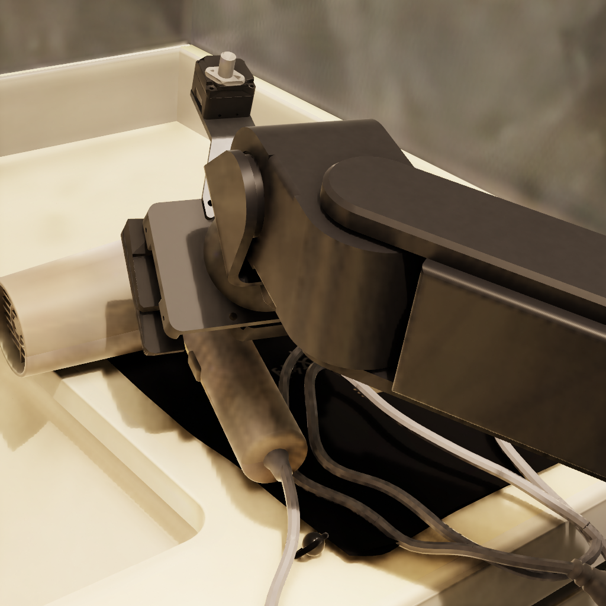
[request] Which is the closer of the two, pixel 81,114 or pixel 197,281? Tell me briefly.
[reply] pixel 197,281
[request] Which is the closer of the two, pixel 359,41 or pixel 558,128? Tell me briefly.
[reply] pixel 558,128
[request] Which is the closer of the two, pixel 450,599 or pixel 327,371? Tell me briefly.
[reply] pixel 450,599
